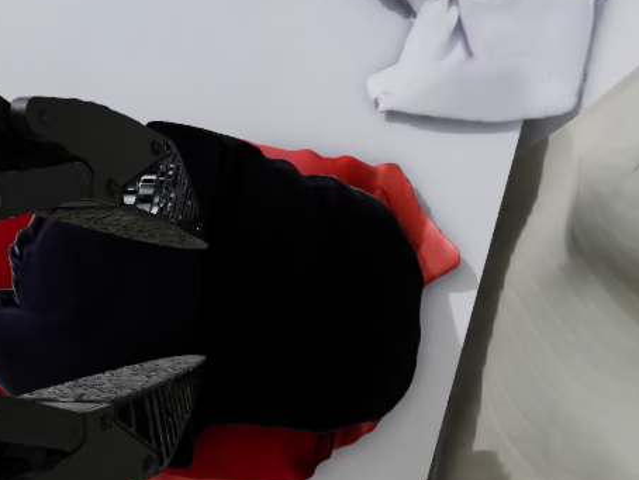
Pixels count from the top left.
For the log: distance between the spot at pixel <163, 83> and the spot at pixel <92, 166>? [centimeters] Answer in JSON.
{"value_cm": 18.7}
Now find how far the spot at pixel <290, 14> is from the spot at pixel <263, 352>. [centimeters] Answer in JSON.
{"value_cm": 19.8}
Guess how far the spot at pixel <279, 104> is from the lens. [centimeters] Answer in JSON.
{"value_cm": 29.7}
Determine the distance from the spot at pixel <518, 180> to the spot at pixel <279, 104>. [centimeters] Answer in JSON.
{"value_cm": 17.4}
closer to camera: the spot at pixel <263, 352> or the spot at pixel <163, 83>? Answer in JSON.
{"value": "spot at pixel <263, 352>"}
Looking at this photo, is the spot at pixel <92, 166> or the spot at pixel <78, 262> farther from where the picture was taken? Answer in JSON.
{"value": "spot at pixel <78, 262>"}
